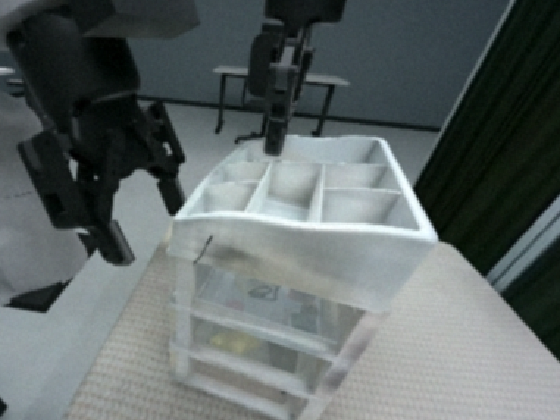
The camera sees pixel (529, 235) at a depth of 635 millimetres.
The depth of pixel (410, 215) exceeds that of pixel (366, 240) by 26 millimetres.
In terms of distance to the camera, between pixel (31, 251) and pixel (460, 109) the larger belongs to pixel (460, 109).
